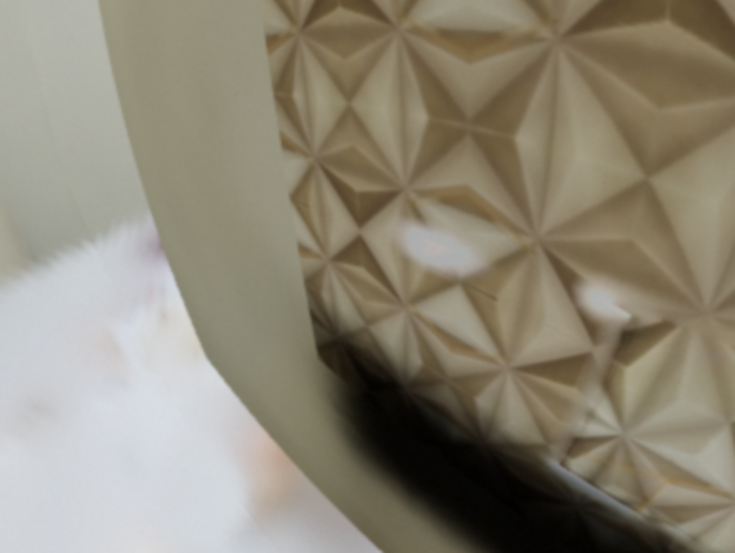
distance the spot at pixel (x=266, y=230) and the spot at pixel (x=416, y=483)
[meters] Round it. Just the number.
0.37
camera to the spot at pixel (x=468, y=550) distance pls
[meters] Round it. Just the number.
0.47
The spot at pixel (x=468, y=550) from the spot at pixel (x=230, y=274), distance? [meters] Round it. Just the number.
0.57
The spot at pixel (x=245, y=170) — depth? [meters] Round it. Just the number.
0.44
What distance separates the spot at pixel (x=416, y=483) from the camera? [meters] Round it. Just the number.
0.49
I'd like the distance from the camera to the spot at pixel (x=192, y=63). [meters] Round it. Just the number.
0.43
i need the depth for the spot at pixel (x=266, y=230)
[meters] Round it. Just the number.
0.47
Range to the spot at pixel (x=149, y=40)? [meters] Round it. Just the number.
0.52
